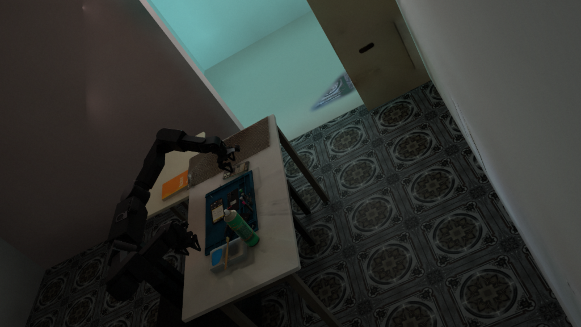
What's the depth of the green spray can at (245, 235) in this frame (meters)? Digits only.
2.3
distance the translucent plastic box at (238, 252) and the black phone back cover at (234, 202)
(Unit: meters) Digits only.
0.4
Report the depth value at the translucent grey phone at (241, 167). (Unit: meters) Digits only.
2.9
From the camera, how far is the black phone back cover at (234, 202) (meters)? Digits only.
2.7
Along the viewing direction, how far away is the translucent plastic box at (238, 252) (meters)? Digits only.
2.4
Estimate how far the green spray can at (245, 235) lies from the translucent grey phone at (241, 167) in the physical scene. (Unit: meters) Digits only.
0.6
how far away is the spot at pixel (213, 214) from the camera in this shot
(Unit: meters) Digits only.
2.7
Length of the straight line joining the spot at pixel (232, 206) and the spot at pixel (144, 175) (meters)? Digits only.
0.5
